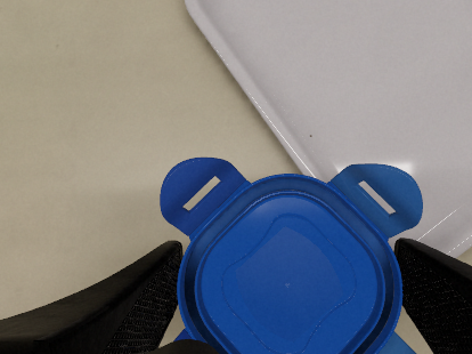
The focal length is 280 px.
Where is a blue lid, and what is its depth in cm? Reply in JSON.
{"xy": [242, 259], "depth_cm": 11.3}
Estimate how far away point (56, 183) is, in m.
0.18
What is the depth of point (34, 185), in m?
0.18
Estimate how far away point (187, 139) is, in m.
0.19
